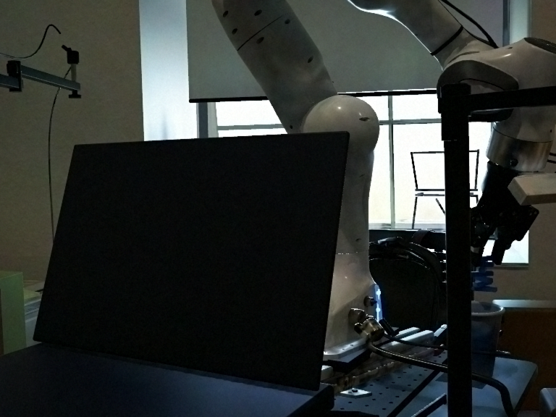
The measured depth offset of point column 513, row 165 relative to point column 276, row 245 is 26.1 centimeters.
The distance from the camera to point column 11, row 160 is 226.4 centimeters.
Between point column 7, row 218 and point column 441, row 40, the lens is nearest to point column 441, row 40.
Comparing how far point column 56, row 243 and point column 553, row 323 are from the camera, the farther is point column 553, row 323.
